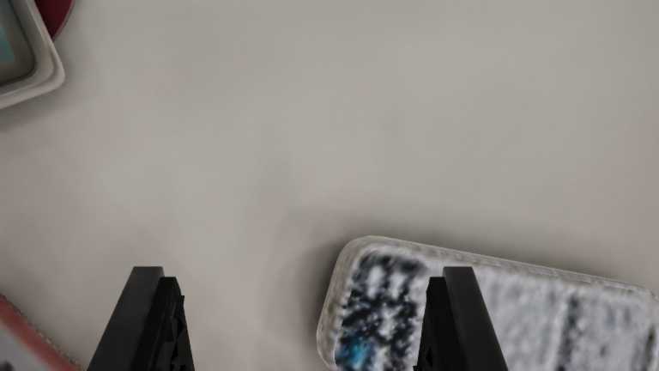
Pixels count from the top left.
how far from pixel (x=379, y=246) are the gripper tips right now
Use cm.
11.4 centimeters
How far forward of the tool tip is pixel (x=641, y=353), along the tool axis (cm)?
9.7 centimeters
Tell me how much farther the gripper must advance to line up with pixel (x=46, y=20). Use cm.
12.2 centimeters
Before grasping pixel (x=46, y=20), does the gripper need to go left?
yes
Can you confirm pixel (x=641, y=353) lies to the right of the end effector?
yes
